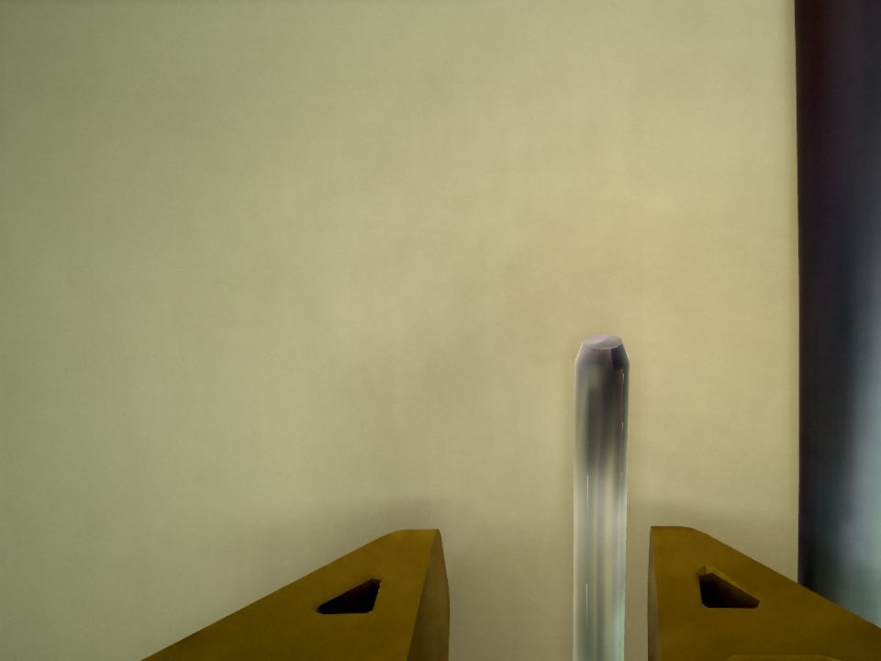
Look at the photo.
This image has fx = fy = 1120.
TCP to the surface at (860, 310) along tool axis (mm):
6
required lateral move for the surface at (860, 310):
right
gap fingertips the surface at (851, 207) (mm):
43
